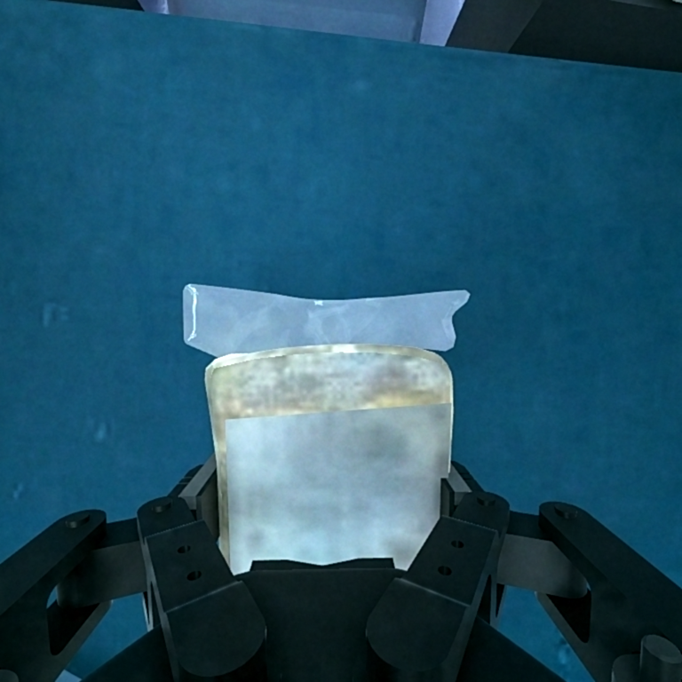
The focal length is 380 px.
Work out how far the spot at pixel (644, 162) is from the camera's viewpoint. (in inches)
I'd say 8.3 in.
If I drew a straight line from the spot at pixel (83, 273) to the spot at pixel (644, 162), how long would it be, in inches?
It comes to 12.4 in.
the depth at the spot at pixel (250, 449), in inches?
That's 4.6 in.
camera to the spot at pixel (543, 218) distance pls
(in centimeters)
Estimated at 21.1 cm.
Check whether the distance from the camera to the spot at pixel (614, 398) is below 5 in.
no
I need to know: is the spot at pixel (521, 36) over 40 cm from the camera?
no
